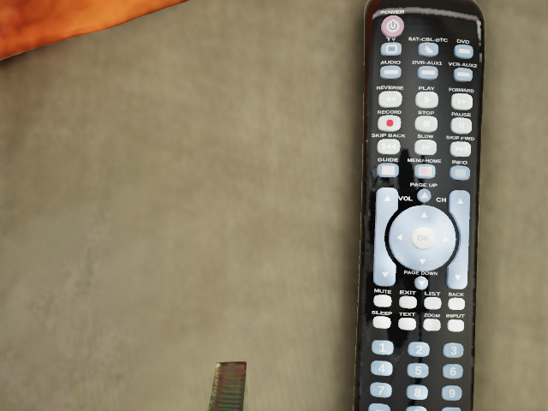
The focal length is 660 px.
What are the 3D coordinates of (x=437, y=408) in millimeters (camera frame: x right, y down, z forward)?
(65, 80, 260)

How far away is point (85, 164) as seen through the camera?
283 millimetres

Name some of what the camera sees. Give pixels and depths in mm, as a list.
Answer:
- remote (425, 355): 258 mm

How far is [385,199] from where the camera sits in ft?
0.850

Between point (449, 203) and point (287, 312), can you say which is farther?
point (287, 312)

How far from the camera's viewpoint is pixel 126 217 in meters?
0.282

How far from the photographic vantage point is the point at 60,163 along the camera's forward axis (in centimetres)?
28.3

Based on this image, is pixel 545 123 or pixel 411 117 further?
pixel 545 123

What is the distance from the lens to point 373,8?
26.4cm

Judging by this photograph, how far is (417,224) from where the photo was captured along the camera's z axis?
0.258 metres

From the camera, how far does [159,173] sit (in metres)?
0.282

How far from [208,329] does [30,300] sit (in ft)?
0.253

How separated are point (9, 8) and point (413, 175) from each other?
0.172 meters

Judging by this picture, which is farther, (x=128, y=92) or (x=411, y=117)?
(x=128, y=92)

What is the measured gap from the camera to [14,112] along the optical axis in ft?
0.938

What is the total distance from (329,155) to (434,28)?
0.066 meters

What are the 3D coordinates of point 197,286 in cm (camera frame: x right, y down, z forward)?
(-3.3, 3.5, 28.2)

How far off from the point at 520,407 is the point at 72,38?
0.249 metres
